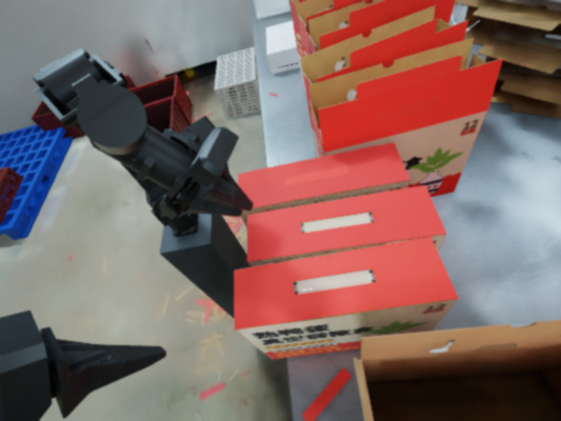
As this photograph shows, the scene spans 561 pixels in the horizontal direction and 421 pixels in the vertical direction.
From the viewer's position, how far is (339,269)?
416 mm

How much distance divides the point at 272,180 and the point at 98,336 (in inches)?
59.68

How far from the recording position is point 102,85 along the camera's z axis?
0.26 m

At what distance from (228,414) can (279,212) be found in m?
1.12

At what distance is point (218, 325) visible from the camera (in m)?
1.43

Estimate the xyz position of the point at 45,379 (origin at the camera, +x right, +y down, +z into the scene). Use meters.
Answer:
(-0.117, 0.084, 0.146)

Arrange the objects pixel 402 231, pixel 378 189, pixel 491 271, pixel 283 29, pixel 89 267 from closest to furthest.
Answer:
pixel 402 231 → pixel 378 189 → pixel 491 271 → pixel 283 29 → pixel 89 267

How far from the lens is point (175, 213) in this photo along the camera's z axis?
0.43m

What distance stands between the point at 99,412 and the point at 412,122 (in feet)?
5.45

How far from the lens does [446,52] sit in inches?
20.79

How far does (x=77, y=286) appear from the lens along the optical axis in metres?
1.72

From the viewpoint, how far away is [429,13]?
1.985 ft

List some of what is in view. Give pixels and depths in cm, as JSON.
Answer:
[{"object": "plastic crate", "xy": [253, 77], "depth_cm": 214.3}, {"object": "red cardboard box", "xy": [402, 291], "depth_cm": 38.5}]

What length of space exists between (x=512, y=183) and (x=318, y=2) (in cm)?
60.9

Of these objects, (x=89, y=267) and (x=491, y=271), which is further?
(x=89, y=267)

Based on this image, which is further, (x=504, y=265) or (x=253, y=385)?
(x=253, y=385)

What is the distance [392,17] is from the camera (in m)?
0.62

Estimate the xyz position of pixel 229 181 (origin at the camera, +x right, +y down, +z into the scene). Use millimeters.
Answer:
(-66, -37, 392)
